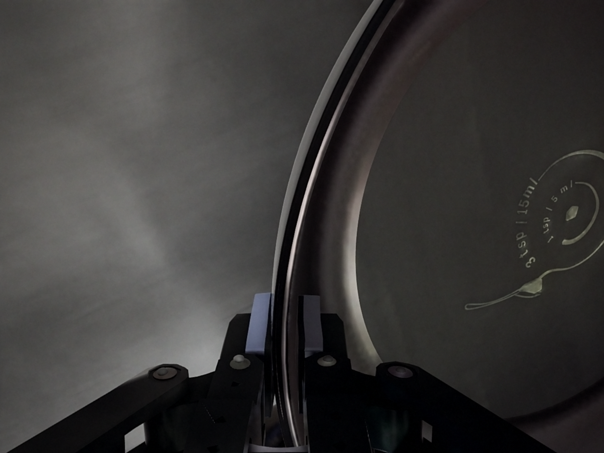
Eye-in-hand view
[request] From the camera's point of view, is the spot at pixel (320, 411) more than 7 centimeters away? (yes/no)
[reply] yes
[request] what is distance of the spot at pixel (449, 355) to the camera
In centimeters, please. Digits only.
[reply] 28.4
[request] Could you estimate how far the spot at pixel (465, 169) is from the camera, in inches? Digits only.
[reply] 10.0
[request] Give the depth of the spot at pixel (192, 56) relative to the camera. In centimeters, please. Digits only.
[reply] 24.5
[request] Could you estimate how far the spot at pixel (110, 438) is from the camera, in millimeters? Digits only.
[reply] 143
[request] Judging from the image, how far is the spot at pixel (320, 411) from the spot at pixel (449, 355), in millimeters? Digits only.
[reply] 157
